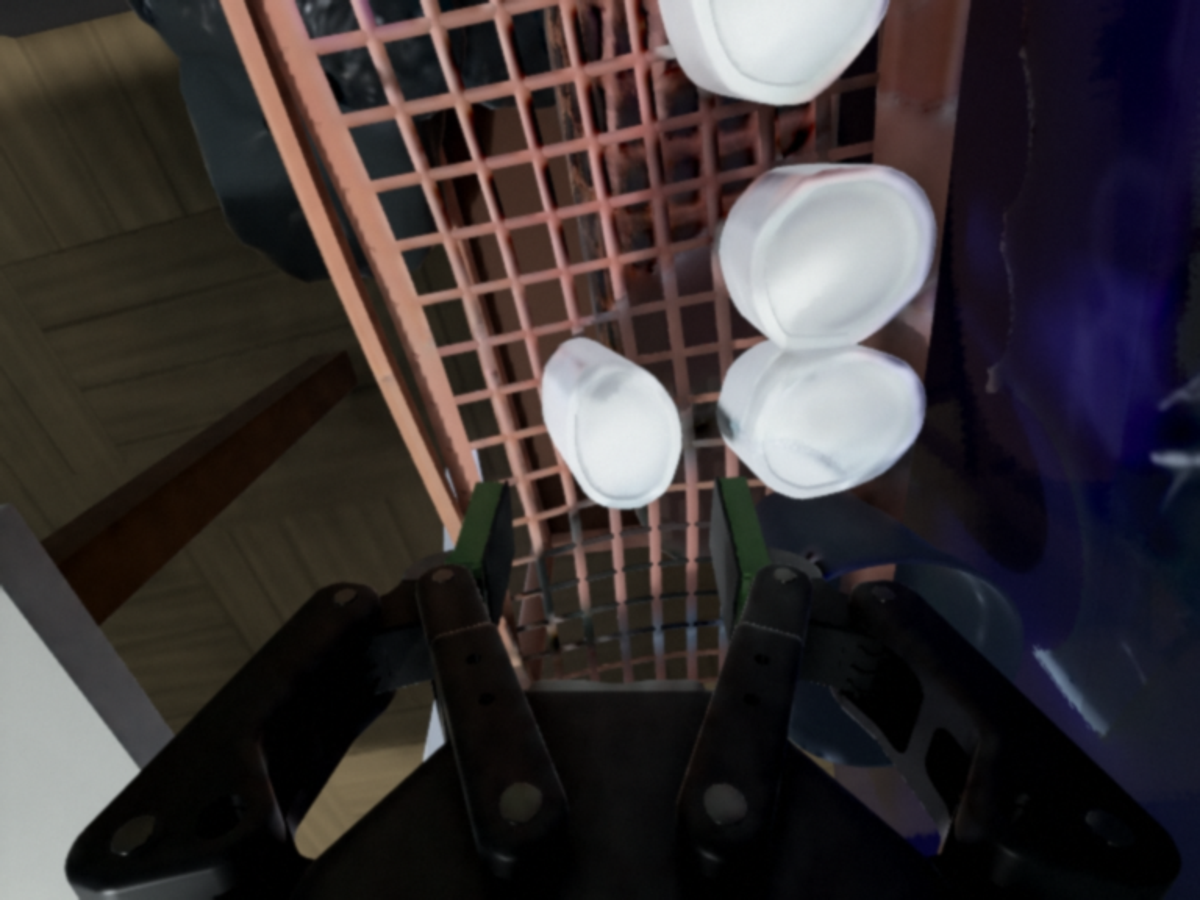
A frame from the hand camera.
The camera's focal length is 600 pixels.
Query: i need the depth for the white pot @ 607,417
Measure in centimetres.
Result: 20.9 centimetres
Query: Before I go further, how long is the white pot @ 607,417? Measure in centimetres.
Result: 6.9 centimetres
